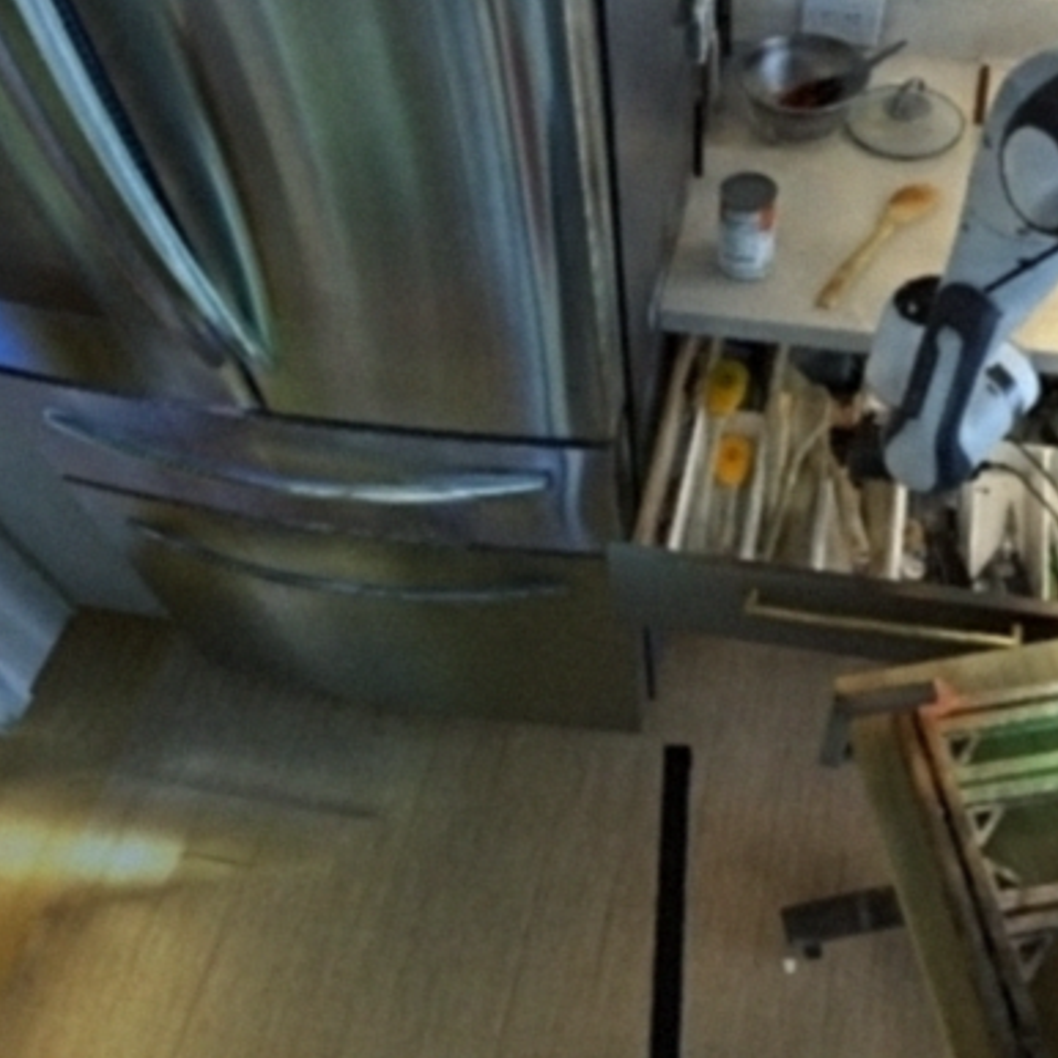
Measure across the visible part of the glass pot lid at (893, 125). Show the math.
Real size ~ 16.9 cm
Edge pixels: (852, 138), (956, 106)
Size in pixels = sqrt((956 - 852)**2 + (138 - 106)**2) = 109 px
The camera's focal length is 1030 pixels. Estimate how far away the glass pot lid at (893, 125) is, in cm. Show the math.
Distance = focal length * real size / size in pixels = 1030 * 16.9 / 109 = 159.7 cm
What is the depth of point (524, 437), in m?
1.33
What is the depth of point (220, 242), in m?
1.11
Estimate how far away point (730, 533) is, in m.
1.37
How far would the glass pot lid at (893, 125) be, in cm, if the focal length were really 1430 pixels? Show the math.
Distance = focal length * real size / size in pixels = 1430 * 16.9 / 109 = 221.7 cm
